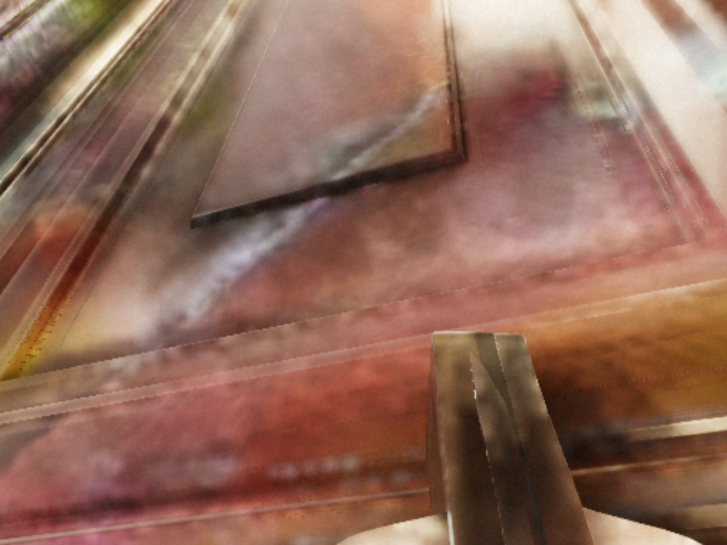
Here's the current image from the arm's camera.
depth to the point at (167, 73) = 28.1 centimetres
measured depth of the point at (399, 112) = 17.5 centimetres
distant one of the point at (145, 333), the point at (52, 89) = the point at (52, 89)
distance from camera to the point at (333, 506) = 9.2 centimetres
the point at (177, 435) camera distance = 10.9 centimetres
